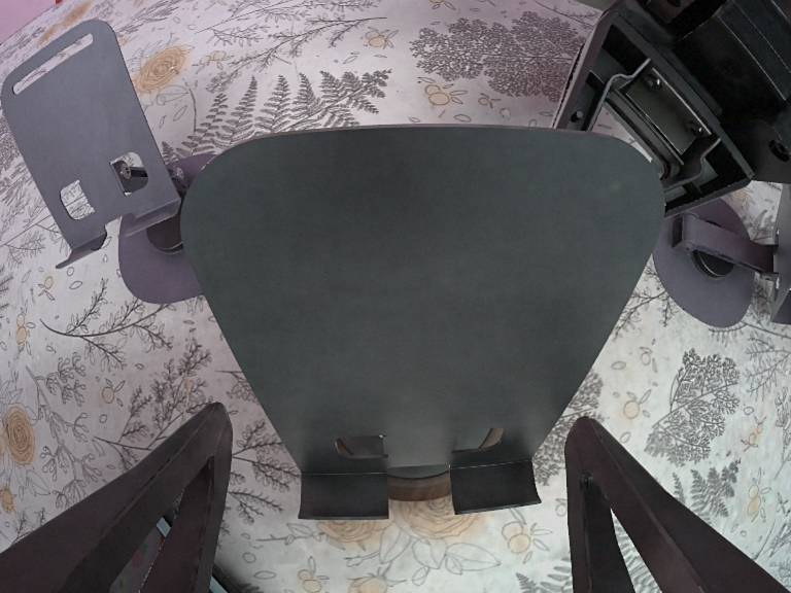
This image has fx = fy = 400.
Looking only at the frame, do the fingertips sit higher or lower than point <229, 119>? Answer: lower
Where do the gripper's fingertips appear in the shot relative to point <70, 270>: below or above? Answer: below
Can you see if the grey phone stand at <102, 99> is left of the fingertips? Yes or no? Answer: yes
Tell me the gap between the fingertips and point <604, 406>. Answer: 118 millimeters
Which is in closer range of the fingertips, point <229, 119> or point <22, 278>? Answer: point <229, 119>
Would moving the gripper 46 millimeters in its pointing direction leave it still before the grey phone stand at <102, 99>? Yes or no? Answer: yes
